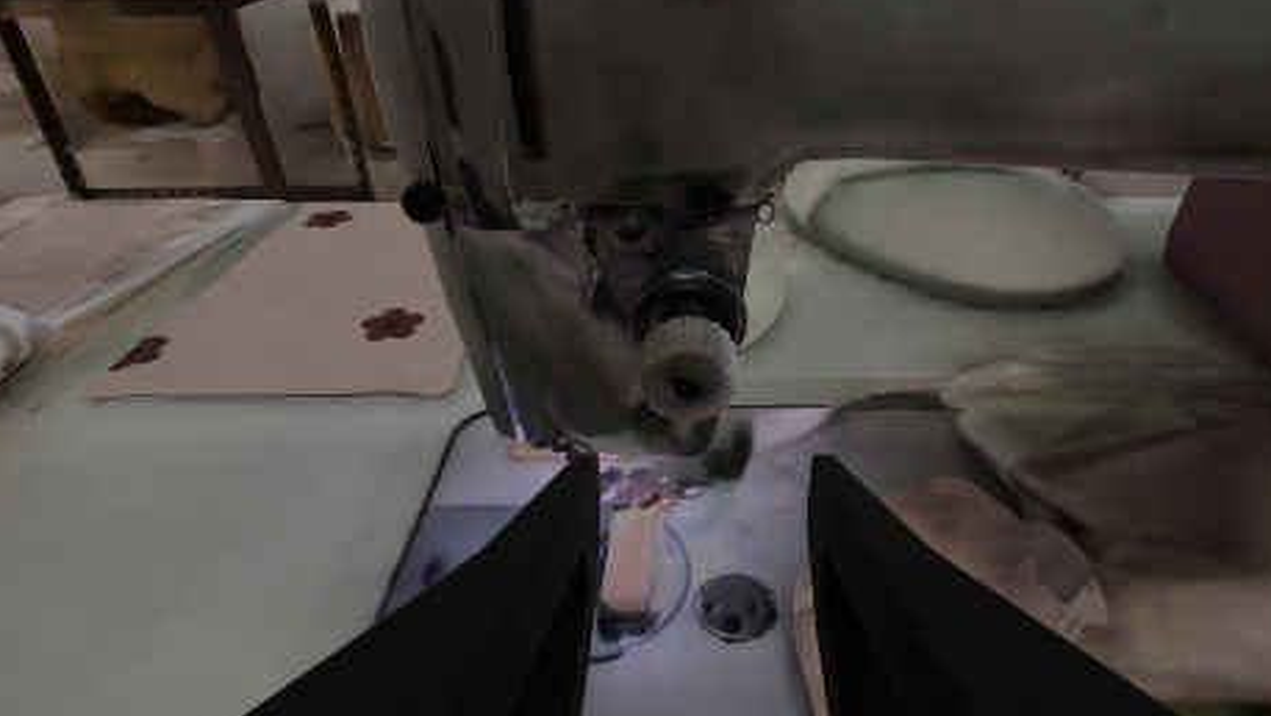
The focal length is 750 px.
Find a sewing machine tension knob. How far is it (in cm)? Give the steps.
Location: (670, 370)
Opposite edges: (688, 313), (688, 421)
Size in pixels = 421 - 313 = 108 px
Physical size ≈ 2.0 cm
Depth = focal length · physical size / size in pixels = 750 · 2.0 / 108 = 13.9 cm
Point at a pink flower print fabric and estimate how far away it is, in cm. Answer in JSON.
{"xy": [292, 306], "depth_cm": 40.5}
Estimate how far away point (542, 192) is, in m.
0.146
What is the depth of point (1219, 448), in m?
0.261
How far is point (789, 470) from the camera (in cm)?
29.5
